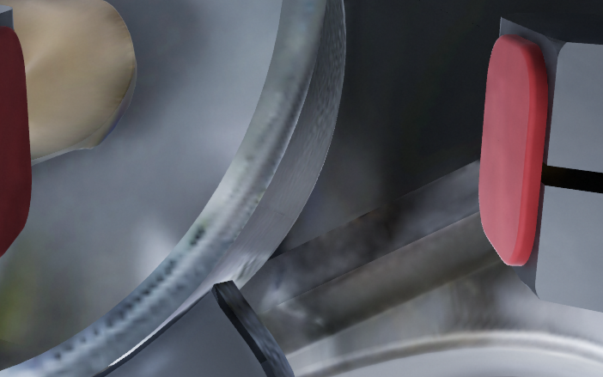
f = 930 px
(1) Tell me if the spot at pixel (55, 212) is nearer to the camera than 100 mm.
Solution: No
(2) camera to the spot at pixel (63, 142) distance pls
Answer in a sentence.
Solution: The spot at pixel (63, 142) is at a depth of 246 mm.
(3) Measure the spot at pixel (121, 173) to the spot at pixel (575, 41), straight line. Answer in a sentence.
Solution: The distance of the spot at pixel (121, 173) from the spot at pixel (575, 41) is about 164 mm.
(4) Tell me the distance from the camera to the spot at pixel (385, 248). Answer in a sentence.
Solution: The photo places the spot at pixel (385, 248) at a depth of 236 mm.
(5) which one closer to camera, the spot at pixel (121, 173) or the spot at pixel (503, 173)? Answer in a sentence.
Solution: Of the spot at pixel (121, 173) and the spot at pixel (503, 173), the lower depth value goes to the spot at pixel (503, 173).
